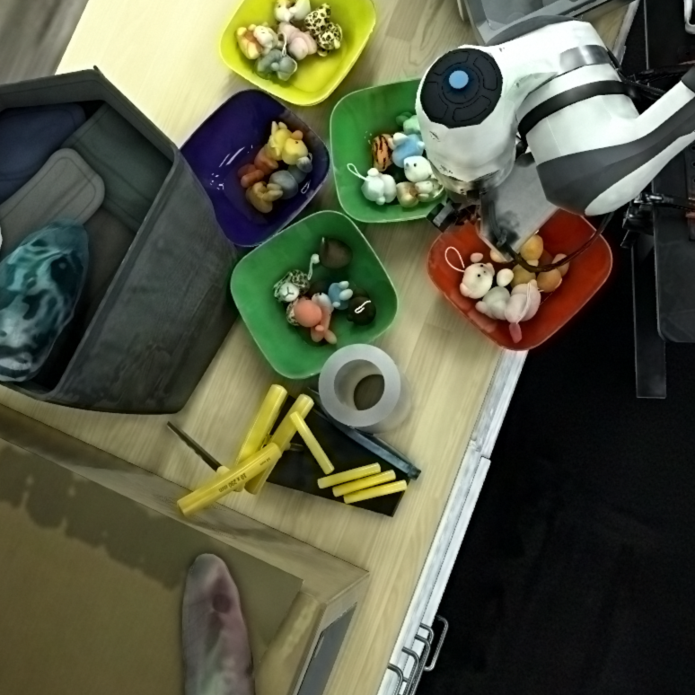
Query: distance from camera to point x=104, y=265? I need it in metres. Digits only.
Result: 1.0
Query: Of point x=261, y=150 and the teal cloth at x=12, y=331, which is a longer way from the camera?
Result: point x=261, y=150
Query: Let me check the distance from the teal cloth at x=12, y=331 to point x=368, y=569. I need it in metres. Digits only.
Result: 0.6
